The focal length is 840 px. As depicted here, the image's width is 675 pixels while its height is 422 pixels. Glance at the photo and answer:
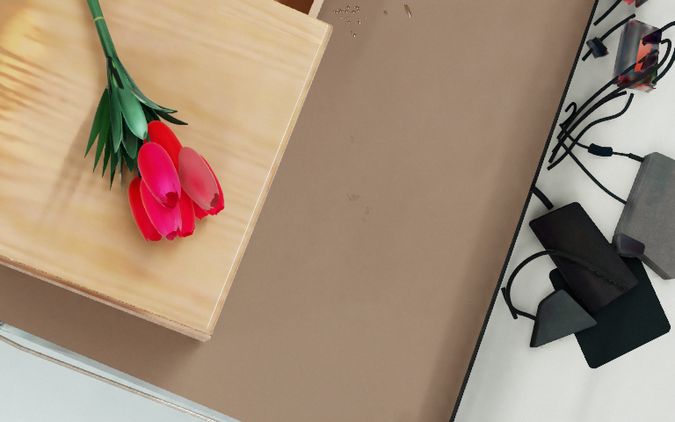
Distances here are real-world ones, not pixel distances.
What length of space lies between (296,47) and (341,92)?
0.36 meters

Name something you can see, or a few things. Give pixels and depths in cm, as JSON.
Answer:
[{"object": "red tulip bouquet", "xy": [156, 203], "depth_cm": 73.9}, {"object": "dark grey adapter", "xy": [547, 325], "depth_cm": 121.7}]

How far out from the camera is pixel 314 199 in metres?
1.21

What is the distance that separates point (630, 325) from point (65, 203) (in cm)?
85.6

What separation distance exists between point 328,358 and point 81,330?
13.22 inches

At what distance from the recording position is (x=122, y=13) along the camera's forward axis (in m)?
0.85

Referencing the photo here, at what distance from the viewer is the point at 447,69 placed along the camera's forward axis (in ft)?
4.19

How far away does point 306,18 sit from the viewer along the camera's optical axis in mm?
891

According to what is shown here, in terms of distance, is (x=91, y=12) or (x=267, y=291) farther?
(x=267, y=291)

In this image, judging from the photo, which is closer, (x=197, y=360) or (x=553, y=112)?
(x=197, y=360)

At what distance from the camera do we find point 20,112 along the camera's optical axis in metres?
0.82

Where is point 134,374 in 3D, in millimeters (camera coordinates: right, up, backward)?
(-270, -219, -1121)

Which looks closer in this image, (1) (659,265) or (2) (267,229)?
(2) (267,229)

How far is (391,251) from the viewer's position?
3.986ft

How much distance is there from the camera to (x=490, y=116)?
1278 mm

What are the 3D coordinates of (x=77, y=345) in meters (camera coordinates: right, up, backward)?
(-0.344, -0.178, -1.113)

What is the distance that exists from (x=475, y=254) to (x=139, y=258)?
575 millimetres

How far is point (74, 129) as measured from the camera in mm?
826
